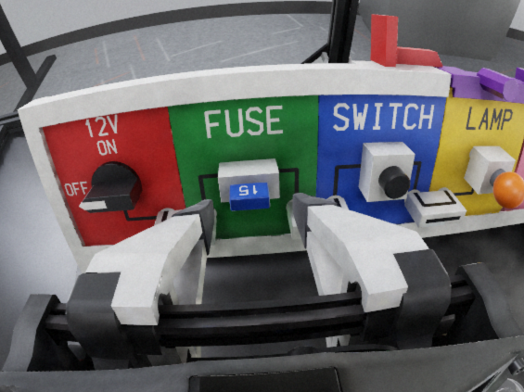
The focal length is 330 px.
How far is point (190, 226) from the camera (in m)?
0.121
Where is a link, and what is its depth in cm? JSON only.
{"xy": [424, 212], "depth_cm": 18.3}
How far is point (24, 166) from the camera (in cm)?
32.0
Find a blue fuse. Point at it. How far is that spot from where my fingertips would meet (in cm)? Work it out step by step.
Where the fingertips would meet: at (252, 201), depth ≈ 16.6 cm
Blue fuse: at (252, 195), depth ≈ 16.3 cm
Forward = object depth - fingertip depth = 16.3 - 16.6 = -0.3 cm
Right of the fingertips ≈ 0.0 cm
Down from the fingertips ≈ -0.3 cm
Distance = √(forward² + right² + down²) = √((-0.3)² + 0.0² + (-0.3)²) = 0.4 cm
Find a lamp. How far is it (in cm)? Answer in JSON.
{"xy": [493, 163], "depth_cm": 16.7}
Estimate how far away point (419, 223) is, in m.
0.186
